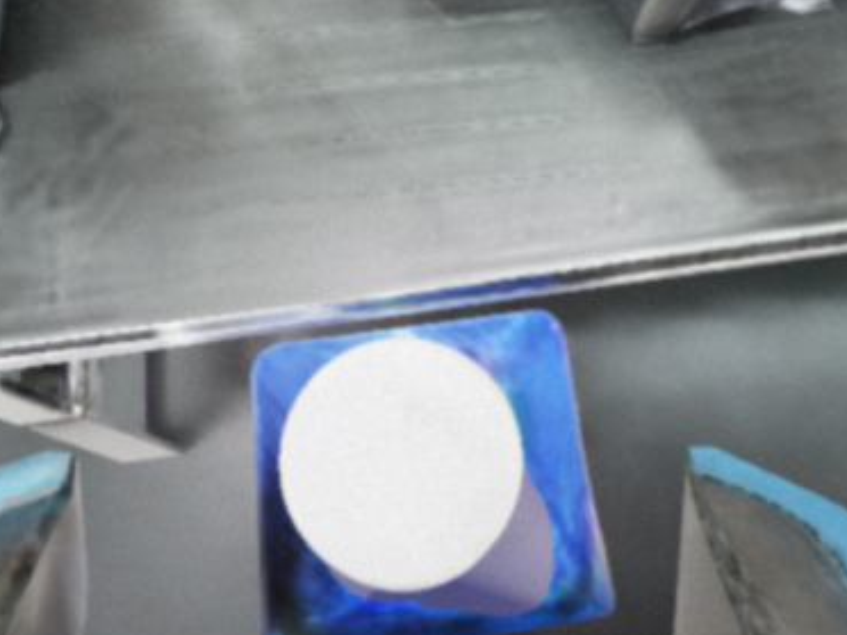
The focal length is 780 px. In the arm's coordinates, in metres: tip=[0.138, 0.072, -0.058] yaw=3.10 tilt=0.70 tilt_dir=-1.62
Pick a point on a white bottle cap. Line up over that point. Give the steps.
White bottle cap: pixel (442, 447)
Where the gripper would land: (393, 520)
Gap right in the picture ≈ 0.008 m
Gap up in the picture ≈ 0.010 m
Picture right, in the arm's axes = (cos(yaw), sin(yaw)) = (cos(3.10), sin(3.10)) = (-0.999, 0.042)
Picture up, in the arm's axes = (-sin(yaw), cos(yaw)) = (-0.042, -0.999)
Move = gap right · picture right + gap up · picture up = 0.008 · (-0.999, 0.042) + 0.010 · (-0.042, -0.999) = (-0.008, -0.010) m
Goal = tip + move = (0.138, 0.072) + (-0.008, -0.010) = (0.130, 0.062) m
Distance to move = √((-0.008)² + (-0.010)²) = 0.013 m
Lined up already (within 0.02 m)? 0.013 < 0.02, so yes
